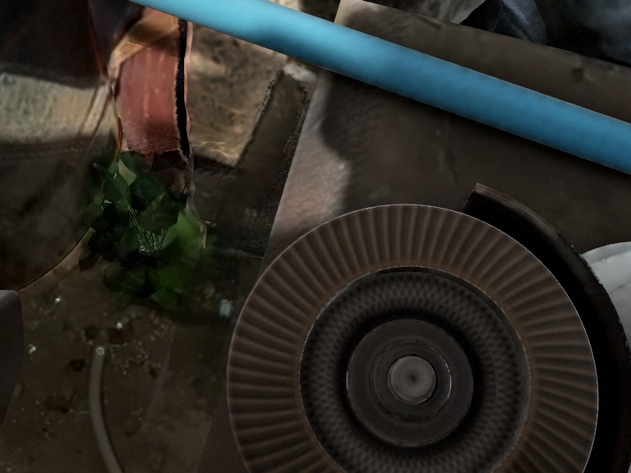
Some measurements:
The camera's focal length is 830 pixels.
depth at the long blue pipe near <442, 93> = 36.3 cm
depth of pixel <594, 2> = 68.2 cm
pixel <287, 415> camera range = 24.5 cm
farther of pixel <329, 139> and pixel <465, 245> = pixel <329, 139>
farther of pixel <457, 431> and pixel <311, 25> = pixel <311, 25>
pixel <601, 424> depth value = 27.1 cm
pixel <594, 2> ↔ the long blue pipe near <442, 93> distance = 38.3 cm
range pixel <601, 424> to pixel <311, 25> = 20.4 cm
